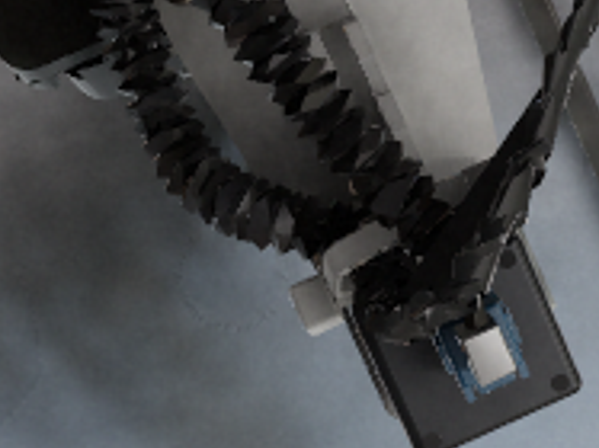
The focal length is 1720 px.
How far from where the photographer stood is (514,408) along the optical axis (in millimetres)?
267

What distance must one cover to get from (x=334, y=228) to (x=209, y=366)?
0.14 meters

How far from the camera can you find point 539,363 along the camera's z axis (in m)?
0.27

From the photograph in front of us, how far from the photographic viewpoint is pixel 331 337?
15.09 inches

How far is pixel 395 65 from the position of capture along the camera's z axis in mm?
277

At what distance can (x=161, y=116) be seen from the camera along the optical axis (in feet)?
0.86

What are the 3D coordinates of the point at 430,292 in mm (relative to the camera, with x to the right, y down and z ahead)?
(17, 9, 227)

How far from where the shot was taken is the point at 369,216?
249 mm

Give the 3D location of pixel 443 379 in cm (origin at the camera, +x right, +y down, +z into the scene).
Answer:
(2.2, 2.4, 26.6)

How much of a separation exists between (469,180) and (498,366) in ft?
0.09

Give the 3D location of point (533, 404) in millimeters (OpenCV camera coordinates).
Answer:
(37, 28, 267)

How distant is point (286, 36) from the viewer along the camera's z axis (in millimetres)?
228

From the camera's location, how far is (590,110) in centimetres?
40.3

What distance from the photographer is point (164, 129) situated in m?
0.26
